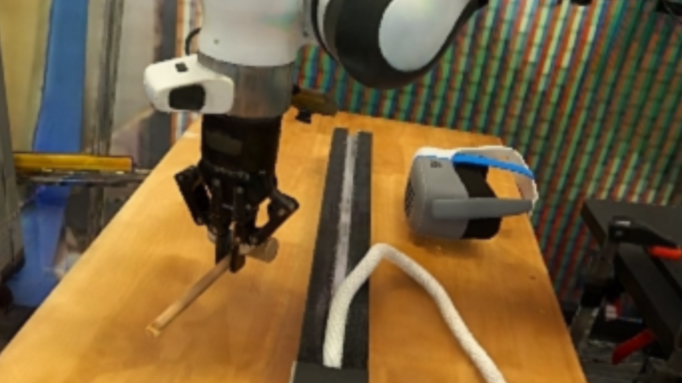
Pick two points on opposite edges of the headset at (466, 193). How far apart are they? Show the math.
True size: about 18.4 cm
Edge pixels: (404, 195), (536, 191)
Size in pixels = sqrt((536 - 404)^2 + (195 - 191)^2) = 132 px
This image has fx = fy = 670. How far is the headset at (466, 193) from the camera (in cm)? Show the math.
Depth = focal length * true size / size in pixels = 670 * 18.4 / 132 = 93.4 cm
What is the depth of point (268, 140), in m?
0.611
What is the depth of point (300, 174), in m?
1.100
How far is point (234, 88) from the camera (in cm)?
56.6
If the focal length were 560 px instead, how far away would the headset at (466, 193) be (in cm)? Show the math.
Depth = focal length * true size / size in pixels = 560 * 18.4 / 132 = 78.1 cm
